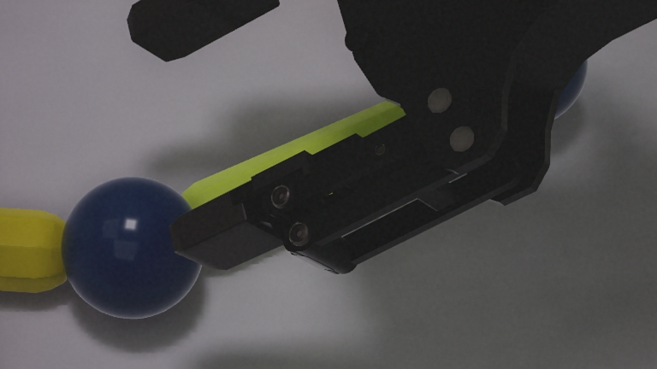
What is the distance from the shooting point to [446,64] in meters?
0.34

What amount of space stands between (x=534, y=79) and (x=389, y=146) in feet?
0.11

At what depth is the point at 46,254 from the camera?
0.41 metres

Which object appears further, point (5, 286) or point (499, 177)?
point (5, 286)

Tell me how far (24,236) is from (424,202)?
107 mm

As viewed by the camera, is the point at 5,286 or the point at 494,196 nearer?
the point at 494,196

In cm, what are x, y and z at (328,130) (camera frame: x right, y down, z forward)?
(0.0, -1.4, 43.3)

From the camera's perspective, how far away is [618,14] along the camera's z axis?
347 mm

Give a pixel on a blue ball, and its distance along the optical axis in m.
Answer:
(101,228), 0.394 m

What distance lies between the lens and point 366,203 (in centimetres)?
34.7

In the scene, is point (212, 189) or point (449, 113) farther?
point (212, 189)

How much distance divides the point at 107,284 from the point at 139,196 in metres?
0.02

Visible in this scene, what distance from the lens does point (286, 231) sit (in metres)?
0.35

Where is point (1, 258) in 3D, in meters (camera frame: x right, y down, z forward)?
(-0.077, 0.017, 0.404)

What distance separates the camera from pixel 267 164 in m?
0.42

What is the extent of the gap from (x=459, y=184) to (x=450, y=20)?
3.4 cm

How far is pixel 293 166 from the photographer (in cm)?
35.8

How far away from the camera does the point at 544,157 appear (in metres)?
0.35
